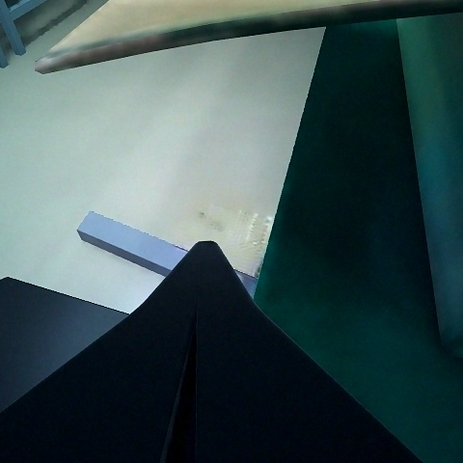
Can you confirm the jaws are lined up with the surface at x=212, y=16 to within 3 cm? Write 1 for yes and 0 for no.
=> 0
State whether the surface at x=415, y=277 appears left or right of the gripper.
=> right
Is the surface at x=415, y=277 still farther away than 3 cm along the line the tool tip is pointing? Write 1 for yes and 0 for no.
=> 1
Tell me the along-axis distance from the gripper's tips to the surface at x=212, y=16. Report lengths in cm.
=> 1.8 cm
